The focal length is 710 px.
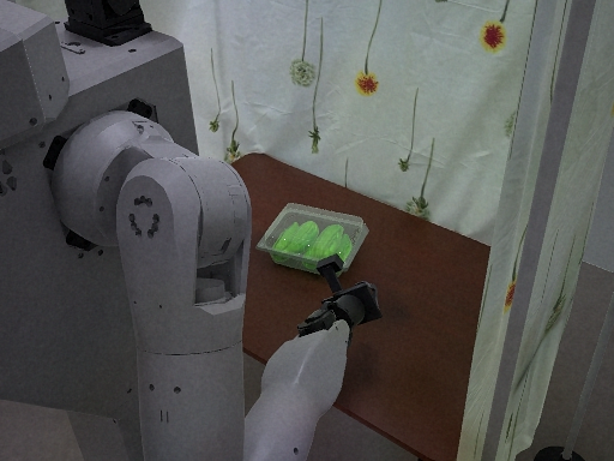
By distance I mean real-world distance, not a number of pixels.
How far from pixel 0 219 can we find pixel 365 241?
1098mm

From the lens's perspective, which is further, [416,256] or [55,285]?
[416,256]

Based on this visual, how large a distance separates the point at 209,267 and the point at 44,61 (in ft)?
0.925

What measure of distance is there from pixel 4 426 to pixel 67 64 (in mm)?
1794

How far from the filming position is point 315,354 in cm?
107.2

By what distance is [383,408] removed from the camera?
1324 mm

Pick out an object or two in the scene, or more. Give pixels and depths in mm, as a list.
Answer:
- clear plastic box (323, 234): 1602 mm

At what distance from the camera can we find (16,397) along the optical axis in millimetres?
834

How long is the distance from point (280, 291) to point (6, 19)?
3.301 ft

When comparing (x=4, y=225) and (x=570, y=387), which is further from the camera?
(x=570, y=387)

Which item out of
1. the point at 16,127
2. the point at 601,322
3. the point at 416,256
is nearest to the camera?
the point at 16,127

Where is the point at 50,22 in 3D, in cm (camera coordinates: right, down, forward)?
(-25.2, -20.4, 69.4)

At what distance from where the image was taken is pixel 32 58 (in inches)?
25.69

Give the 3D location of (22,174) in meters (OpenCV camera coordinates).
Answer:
(-0.294, -0.057, 0.728)

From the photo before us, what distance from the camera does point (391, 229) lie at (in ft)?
5.772

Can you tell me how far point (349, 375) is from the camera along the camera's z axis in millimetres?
1391

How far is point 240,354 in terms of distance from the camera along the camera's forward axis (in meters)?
0.762

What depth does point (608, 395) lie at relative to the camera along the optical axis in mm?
2251
